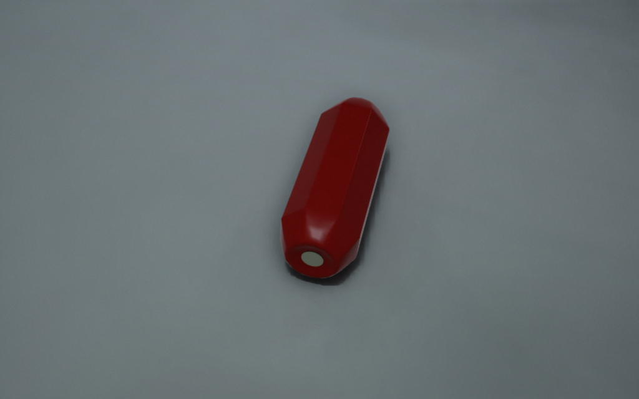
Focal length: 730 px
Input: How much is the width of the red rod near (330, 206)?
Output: ~0.7 inches
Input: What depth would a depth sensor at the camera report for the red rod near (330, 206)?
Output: ~6.5 inches
